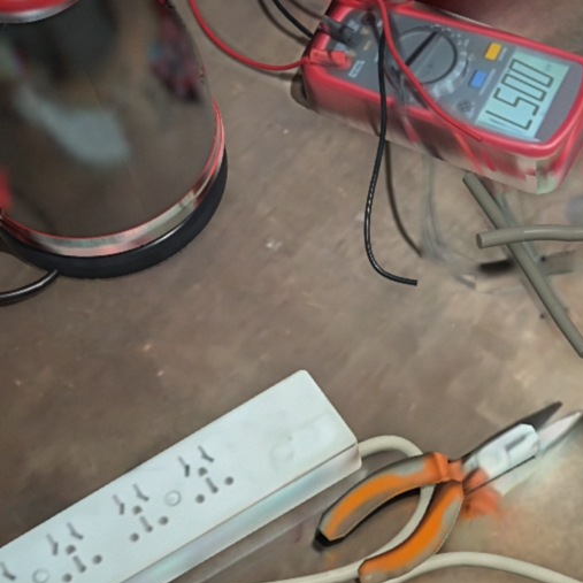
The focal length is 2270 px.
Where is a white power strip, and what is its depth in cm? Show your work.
Position in the image: (188, 478)
Edges: (126, 473), (185, 571)
Apparent span = sqrt((185 - 126)^2 + (571 - 473)^2) = 114 px
True span: about 6.7 cm
Distance from the camera = focal length * true span / apparent span = 2270 * 6.7 / 114 = 133.4 cm
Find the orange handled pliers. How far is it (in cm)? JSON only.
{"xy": [338, 524], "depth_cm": 130.5}
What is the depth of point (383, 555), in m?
1.298
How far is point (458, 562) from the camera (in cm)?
129.9
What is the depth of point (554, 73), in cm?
142.5
